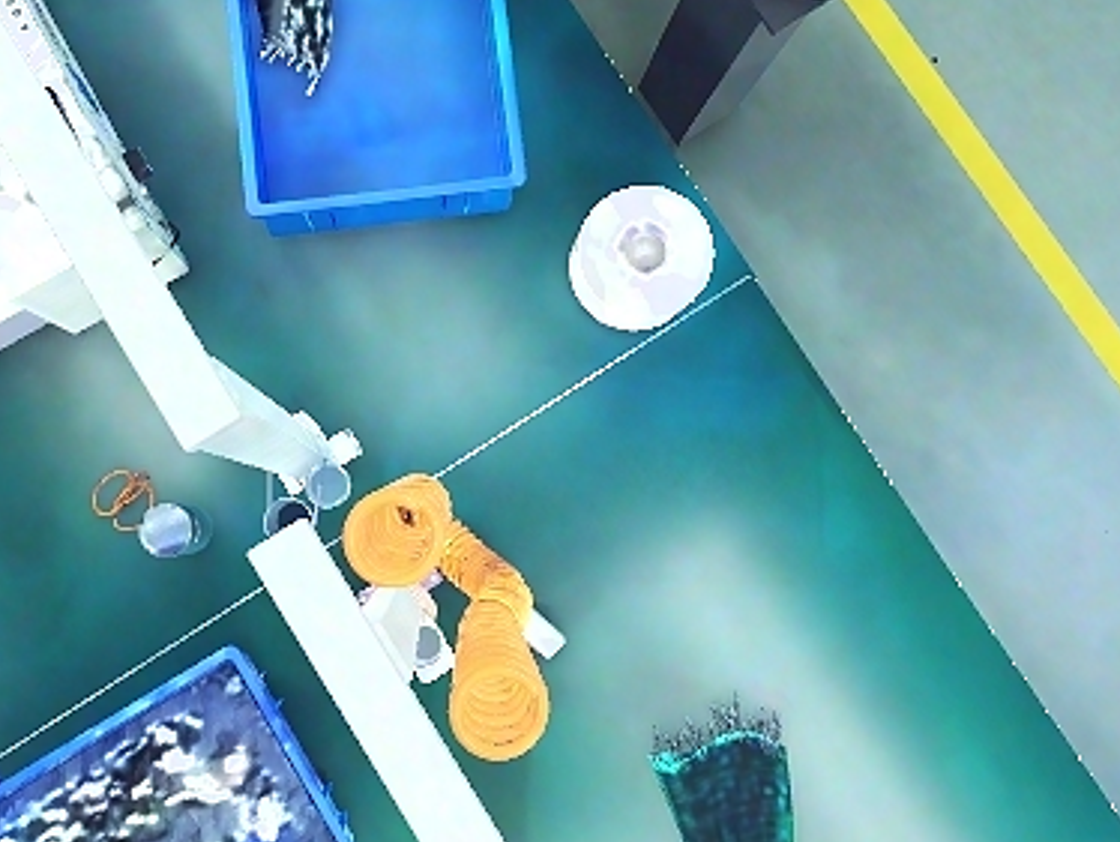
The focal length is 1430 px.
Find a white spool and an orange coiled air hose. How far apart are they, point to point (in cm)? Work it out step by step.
White spool: at (624, 271), depth ≈ 174.4 cm
Orange coiled air hose: at (513, 702), depth ≈ 106.9 cm
Offset in the image plane ≈ 41.1 cm
Depth offset = 174.4 - 106.9 = 67.5 cm
Total distance = sqrt(offset in the image plane^2 + depth offset^2) = sqrt(41.1^2 + 67.5^2) = 79.0 cm
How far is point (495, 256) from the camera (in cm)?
186.5
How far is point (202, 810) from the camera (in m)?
1.664
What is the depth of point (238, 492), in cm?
184.1
